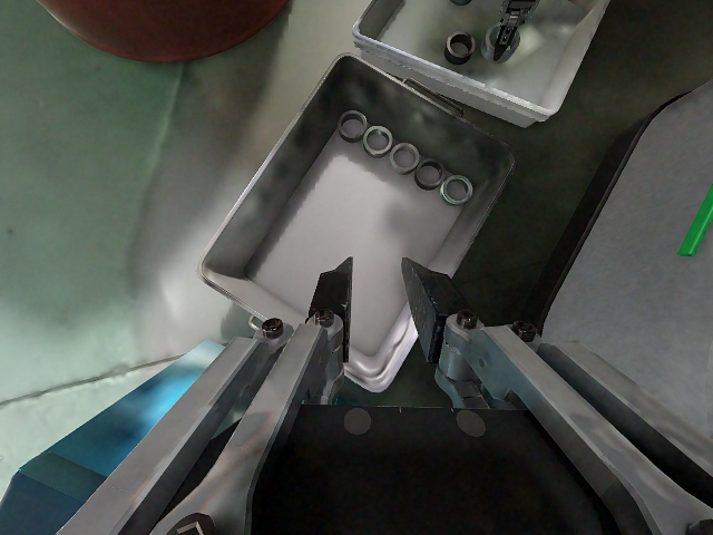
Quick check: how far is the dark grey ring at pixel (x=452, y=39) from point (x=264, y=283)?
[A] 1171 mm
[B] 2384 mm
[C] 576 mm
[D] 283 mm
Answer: [C]
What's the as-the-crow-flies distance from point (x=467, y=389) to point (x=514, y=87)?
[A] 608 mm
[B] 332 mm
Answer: [A]
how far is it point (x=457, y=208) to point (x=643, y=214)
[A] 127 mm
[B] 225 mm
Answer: [B]
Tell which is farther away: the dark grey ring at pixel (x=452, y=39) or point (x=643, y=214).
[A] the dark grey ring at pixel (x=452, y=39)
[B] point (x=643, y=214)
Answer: [A]
